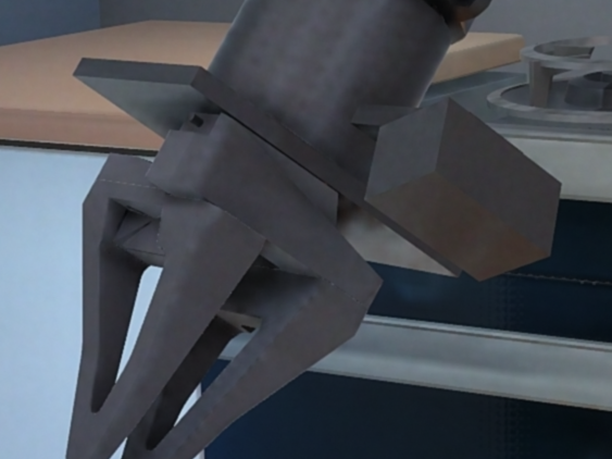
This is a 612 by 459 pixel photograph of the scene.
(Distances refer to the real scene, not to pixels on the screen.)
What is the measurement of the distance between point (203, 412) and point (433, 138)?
0.115 metres

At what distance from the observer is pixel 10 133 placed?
1.974 metres

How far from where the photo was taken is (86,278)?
0.644 meters

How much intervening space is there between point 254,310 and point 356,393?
3.984 ft

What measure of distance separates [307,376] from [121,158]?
4.040ft

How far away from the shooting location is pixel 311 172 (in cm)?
61.8

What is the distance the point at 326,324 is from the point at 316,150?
0.156 feet

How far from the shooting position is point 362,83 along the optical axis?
63.0 cm

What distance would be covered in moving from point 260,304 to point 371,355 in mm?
1182

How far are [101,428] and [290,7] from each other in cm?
12.4

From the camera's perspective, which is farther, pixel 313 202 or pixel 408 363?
pixel 408 363

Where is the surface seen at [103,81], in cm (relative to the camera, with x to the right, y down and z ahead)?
(-5.5, -4.0, 63.8)

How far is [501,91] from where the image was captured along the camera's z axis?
207.4 centimetres

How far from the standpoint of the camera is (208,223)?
600mm

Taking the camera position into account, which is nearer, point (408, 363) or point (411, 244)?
point (411, 244)

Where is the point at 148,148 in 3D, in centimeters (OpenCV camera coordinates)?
(-12.7, -6.6, 189.6)

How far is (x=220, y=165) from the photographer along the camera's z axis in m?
0.603

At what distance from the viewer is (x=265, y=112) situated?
62.4 centimetres

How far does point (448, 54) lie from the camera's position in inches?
87.89

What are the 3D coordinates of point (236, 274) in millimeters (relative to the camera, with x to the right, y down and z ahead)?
(-18, 12, 609)
